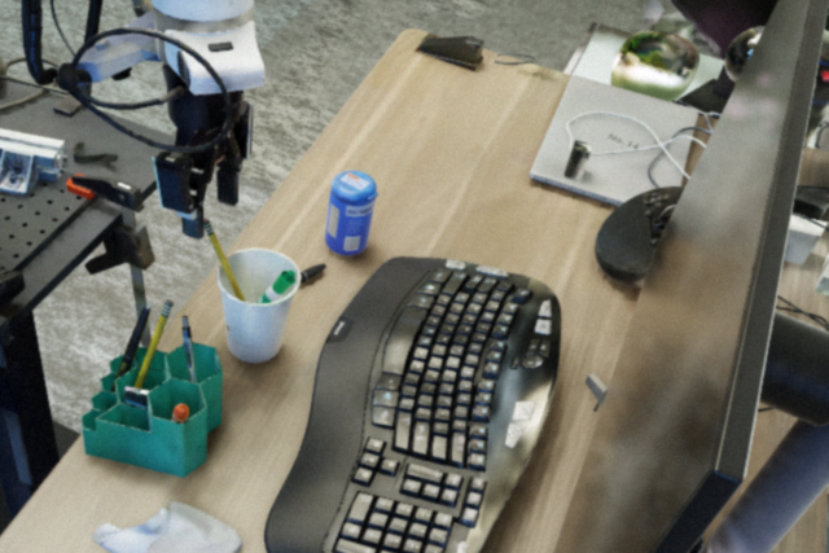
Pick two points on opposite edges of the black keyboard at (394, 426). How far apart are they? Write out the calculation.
Real size ~ 23.2 cm
Endpoints: (312, 400), (524, 468)
Size in pixels = sqrt((524 - 312)**2 + (468 - 400)**2) = 223 px
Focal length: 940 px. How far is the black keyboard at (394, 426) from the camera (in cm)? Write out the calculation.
Depth = focal length * real size / size in pixels = 940 * 23.2 / 223 = 97.8 cm
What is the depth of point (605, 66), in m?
2.008
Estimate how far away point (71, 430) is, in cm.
182.7
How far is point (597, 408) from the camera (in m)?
1.061
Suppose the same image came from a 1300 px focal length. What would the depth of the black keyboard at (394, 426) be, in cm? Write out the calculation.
Depth = focal length * real size / size in pixels = 1300 * 23.2 / 223 = 135.2 cm
